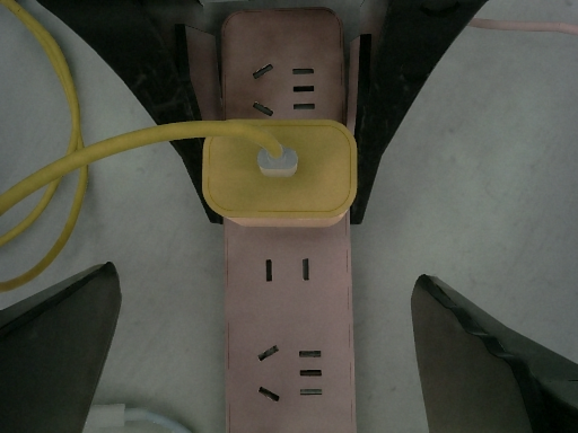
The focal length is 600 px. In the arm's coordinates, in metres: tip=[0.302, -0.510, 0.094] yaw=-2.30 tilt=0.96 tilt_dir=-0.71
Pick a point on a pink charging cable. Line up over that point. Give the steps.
Pink charging cable: at (498, 24)
Where the gripper would land: (278, 265)
Error right in the picture: about 0.070 m
Error up in the picture: about 0.081 m
Picture right, in the arm's axes = (cos(yaw), sin(yaw)) = (cos(-2.30), sin(-2.30)) = (-0.666, -0.746)
Picture up, in the arm's axes = (-sin(yaw), cos(yaw)) = (0.746, -0.666)
Move = error right * picture right + error up * picture up = 0.070 * (-0.666, -0.746) + 0.081 * (0.746, -0.666) = (0.014, -0.106) m
New position = tip + move = (0.302, -0.510) + (0.014, -0.106) = (0.316, -0.616) m
Length of the move = sqrt(0.014^2 + (-0.106)^2) = 0.107 m
Lined up already (within 0.02 m)? 0.107 >= 0.02, so no
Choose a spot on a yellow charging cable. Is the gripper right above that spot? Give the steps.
Yellow charging cable: at (217, 129)
Where the gripper would land: (278, 265)
Error right in the picture: about -0.009 m
Error up in the picture: about 0.028 m
Picture right, in the arm's axes = (cos(yaw), sin(yaw)) = (cos(-2.30), sin(-2.30)) = (-0.666, -0.746)
Picture up, in the arm's axes = (-sin(yaw), cos(yaw)) = (0.746, -0.666)
Move = error right * picture right + error up * picture up = -0.009 * (-0.666, -0.746) + 0.028 * (0.746, -0.666) = (0.027, -0.012) m
New position = tip + move = (0.302, -0.510) + (0.027, -0.012) = (0.329, -0.522) m
Length of the move = sqrt(0.027^2 + (-0.012)^2) = 0.030 m
Lined up (within 0.02 m)? 0.030 >= 0.02, so no
